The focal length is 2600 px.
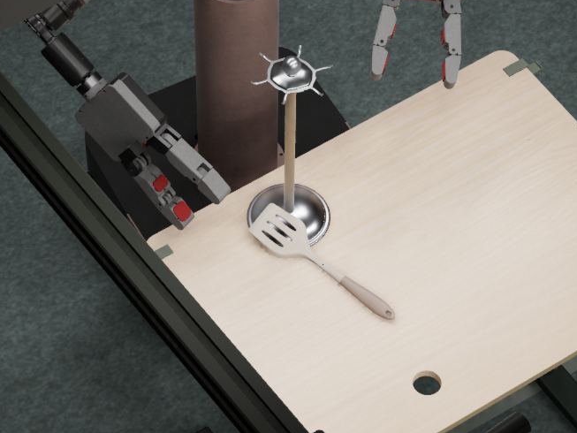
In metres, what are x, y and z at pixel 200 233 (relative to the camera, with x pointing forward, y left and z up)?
(4.541, 0.155, -0.030)

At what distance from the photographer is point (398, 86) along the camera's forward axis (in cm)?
559.9

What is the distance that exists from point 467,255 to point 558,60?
1.23 meters

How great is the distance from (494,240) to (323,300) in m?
0.33

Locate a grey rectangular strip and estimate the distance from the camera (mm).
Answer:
(516, 64), 4764 mm

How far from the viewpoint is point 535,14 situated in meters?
5.72

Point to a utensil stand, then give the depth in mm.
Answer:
(295, 77), 4231 mm

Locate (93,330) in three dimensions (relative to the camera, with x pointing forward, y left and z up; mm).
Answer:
(5225, 393, -230)

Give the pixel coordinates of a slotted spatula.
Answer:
(299, 235)

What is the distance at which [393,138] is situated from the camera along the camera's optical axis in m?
4.67

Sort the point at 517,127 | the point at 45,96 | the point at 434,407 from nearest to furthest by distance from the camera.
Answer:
the point at 434,407, the point at 517,127, the point at 45,96

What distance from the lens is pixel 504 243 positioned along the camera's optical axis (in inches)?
178.55

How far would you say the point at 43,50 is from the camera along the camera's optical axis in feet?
14.23

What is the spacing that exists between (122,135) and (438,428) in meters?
0.72

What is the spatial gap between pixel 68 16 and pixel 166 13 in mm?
1382

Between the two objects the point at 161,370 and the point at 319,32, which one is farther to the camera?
the point at 319,32

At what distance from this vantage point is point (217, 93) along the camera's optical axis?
4.86 m

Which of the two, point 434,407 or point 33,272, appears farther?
point 33,272

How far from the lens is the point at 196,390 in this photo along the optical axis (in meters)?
5.15

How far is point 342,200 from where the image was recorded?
4586mm
